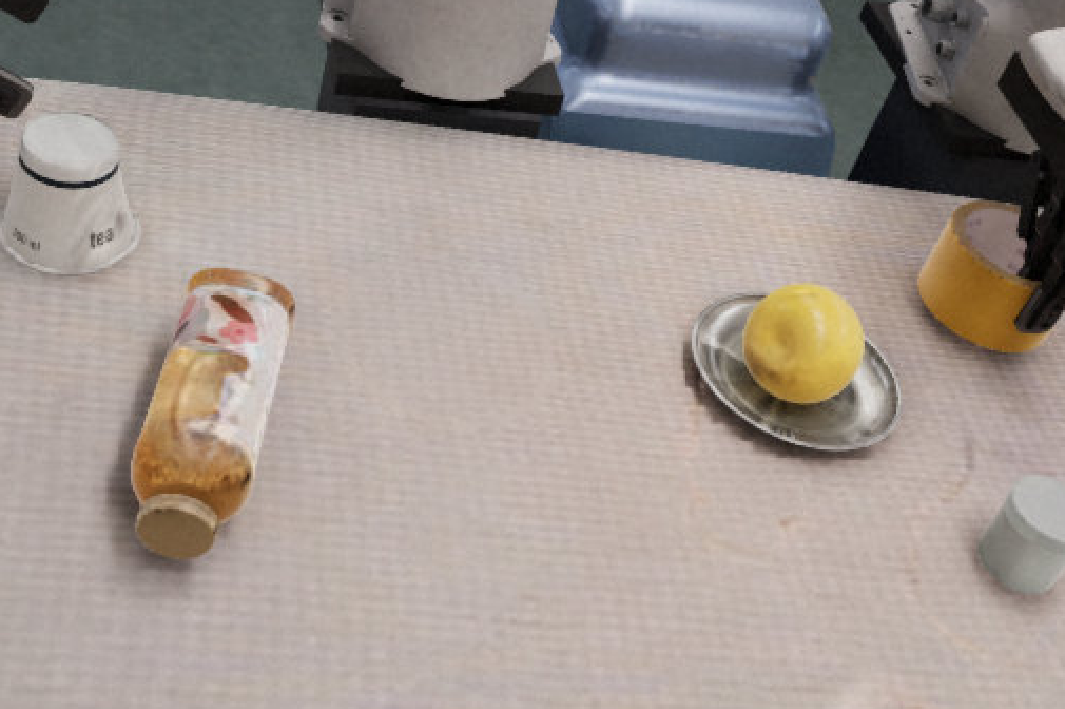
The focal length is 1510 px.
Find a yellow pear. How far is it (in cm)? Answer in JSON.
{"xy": [779, 349], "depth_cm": 91.2}
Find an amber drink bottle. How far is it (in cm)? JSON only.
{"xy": [214, 393], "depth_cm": 75.7}
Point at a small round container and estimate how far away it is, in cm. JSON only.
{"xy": [1007, 568], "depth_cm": 86.1}
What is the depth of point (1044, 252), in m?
0.983
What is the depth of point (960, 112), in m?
1.239
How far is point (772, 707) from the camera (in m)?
0.766
